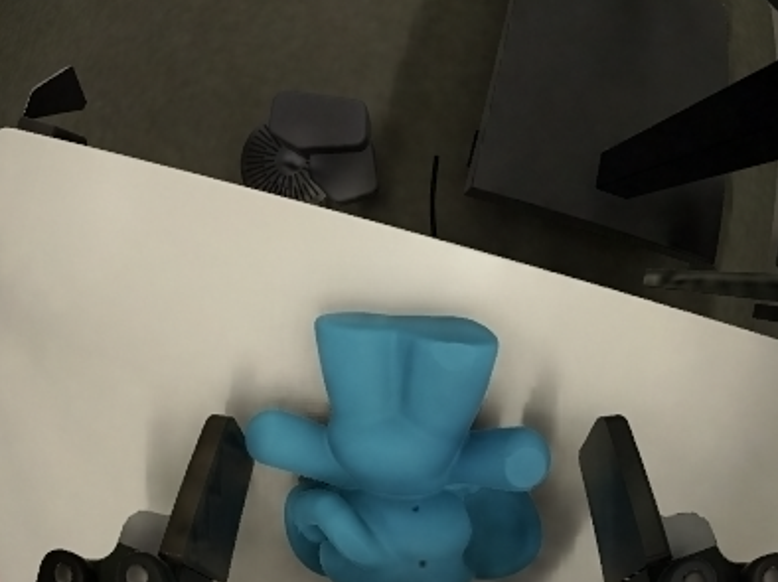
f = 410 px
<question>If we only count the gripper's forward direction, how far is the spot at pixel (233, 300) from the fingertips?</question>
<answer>Looking down the gripper's axis, the fingertips are behind the spot at pixel (233, 300) by 24 mm.</answer>
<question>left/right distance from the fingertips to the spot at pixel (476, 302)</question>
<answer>Centering the tool tip on the spot at pixel (476, 302) calls for a sideways translation of 17 mm right.</answer>
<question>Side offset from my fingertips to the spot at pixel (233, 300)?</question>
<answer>The side-to-side move that centers the gripper on the spot at pixel (233, 300) is 55 mm left.</answer>
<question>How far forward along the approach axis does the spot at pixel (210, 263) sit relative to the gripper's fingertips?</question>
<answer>The along-axis distance from the fingertips to the spot at pixel (210, 263) works out to 30 mm.</answer>
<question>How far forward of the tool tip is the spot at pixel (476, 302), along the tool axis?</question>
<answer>The fingertips would come level with the spot at pixel (476, 302) after a forward move of 27 mm.</answer>
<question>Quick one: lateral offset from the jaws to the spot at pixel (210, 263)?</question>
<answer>In the left-right direction, the spot at pixel (210, 263) is displaced from the claw by 62 mm left.</answer>
